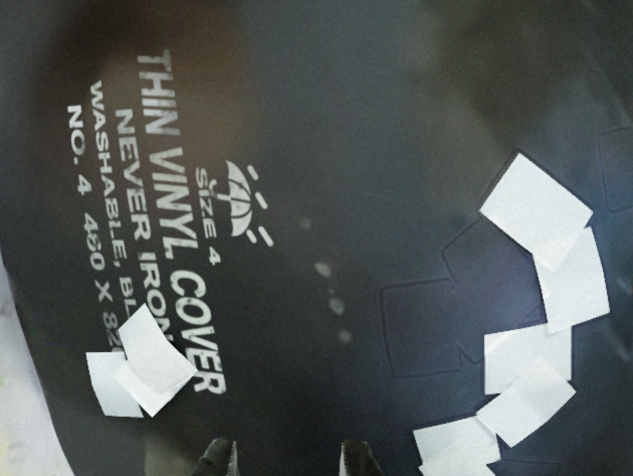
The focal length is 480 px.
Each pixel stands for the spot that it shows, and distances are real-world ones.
**how far between the spot at column 560, row 221 and the spot at column 92, row 458**
I get 21.3 centimetres.

**how far between the spot at column 306, row 329 and the spot at column 558, row 424**
I get 9.4 centimetres.

**how far between the spot at column 494, row 102 and the spot at column 617, row 380**
I get 10.2 centimetres.

